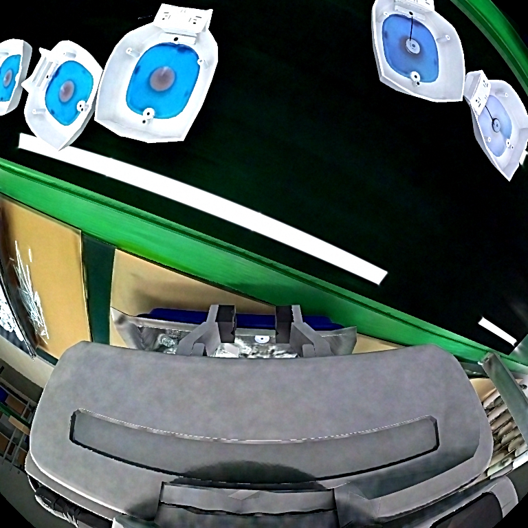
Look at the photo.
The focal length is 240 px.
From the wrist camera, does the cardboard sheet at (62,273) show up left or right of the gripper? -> Left.
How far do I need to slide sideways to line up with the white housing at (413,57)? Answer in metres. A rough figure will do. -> Right by 0.13 m.
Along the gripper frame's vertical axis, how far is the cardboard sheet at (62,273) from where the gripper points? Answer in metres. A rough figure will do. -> Down by 0.02 m.
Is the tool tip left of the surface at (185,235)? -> Nope.
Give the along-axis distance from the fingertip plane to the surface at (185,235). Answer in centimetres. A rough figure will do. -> Approximately 8 cm.
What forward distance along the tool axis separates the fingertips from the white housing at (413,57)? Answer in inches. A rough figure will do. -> Approximately 3 in.
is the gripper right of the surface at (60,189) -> Yep.
